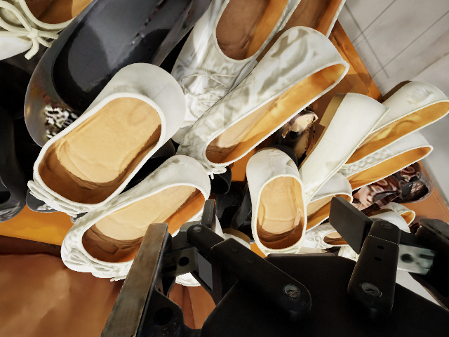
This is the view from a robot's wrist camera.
Moving straight along its axis, the tool tip reaches the level of the white ballet flat near (x=277, y=171) after 6.6 cm.
The lateral offset of the white ballet flat near (x=277, y=171) from the gripper fingertips is 2.2 cm to the right.
Looking down the gripper's axis, the fingertips are behind the point at (x=271, y=175) by 6.5 cm.
The axial distance from the jaws to the point at (x=259, y=39) is 11.3 cm.
Distance from the fingertips to the point at (x=363, y=191): 43.4 cm.
To reach the point at (x=271, y=175), the hand has to go right.
